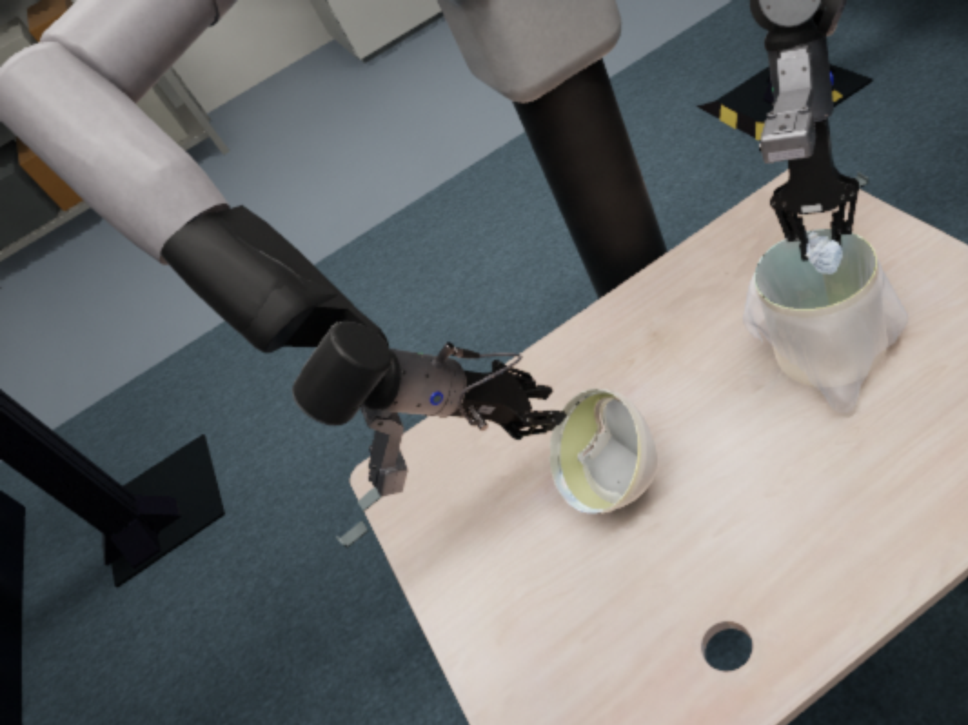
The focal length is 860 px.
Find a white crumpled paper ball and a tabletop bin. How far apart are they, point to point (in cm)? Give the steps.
White crumpled paper ball: pixel (821, 249), depth ≈ 91.8 cm
Tabletop bin: pixel (861, 315), depth ≈ 90.5 cm
Gap across the image ≈ 8.1 cm
Depth gap = 91.8 − 90.5 = 1.3 cm
Distance = √(gap across the image² + depth gap²) = √(8.1² + 1.3²) = 8.2 cm
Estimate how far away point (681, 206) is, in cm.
225.5
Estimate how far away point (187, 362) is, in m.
2.522
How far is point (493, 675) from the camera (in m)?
0.883
